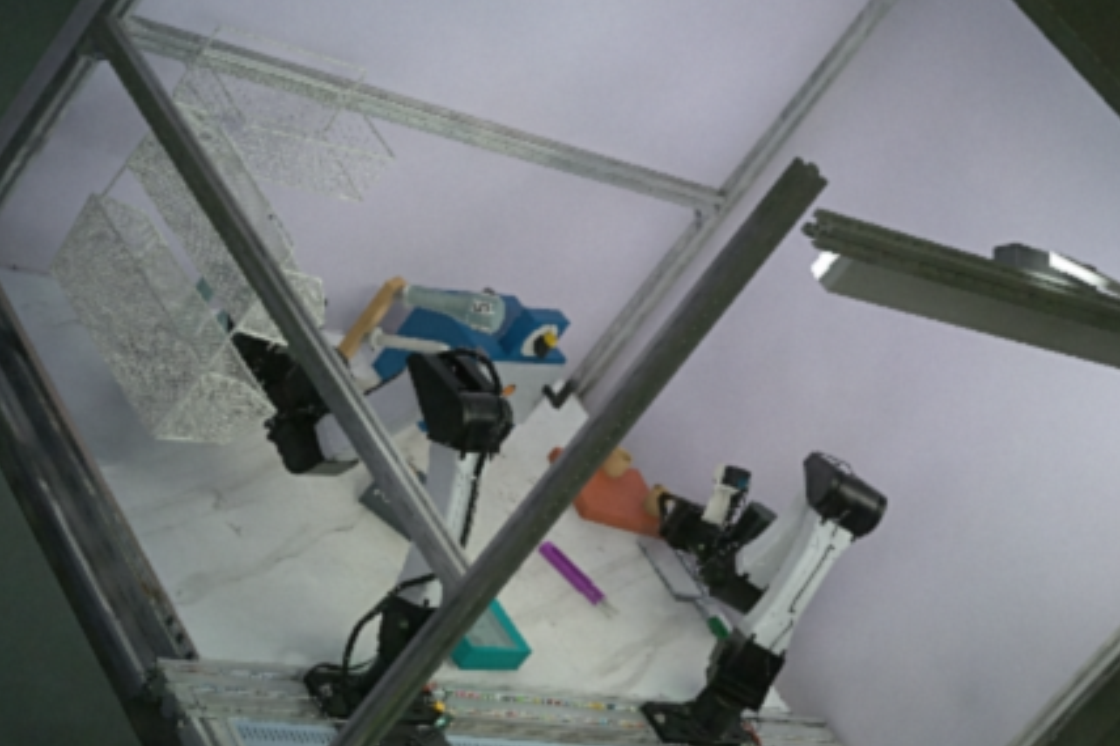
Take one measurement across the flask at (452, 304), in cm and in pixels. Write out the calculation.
True size ≈ 13.7 cm
Endpoints: (408, 293), (504, 317)
Size in pixels = √((504 - 408)² + (317 - 293)²) = 99 px
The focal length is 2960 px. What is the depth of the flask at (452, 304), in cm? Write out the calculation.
Distance from the camera = focal length · true size / size in pixels = 2960 · 13.7 / 99 = 409.6 cm
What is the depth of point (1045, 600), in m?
4.102
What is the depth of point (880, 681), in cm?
426.3
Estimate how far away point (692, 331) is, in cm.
293.9
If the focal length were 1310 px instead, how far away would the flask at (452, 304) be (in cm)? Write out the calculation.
Distance from the camera = focal length · true size / size in pixels = 1310 · 13.7 / 99 = 181.3 cm
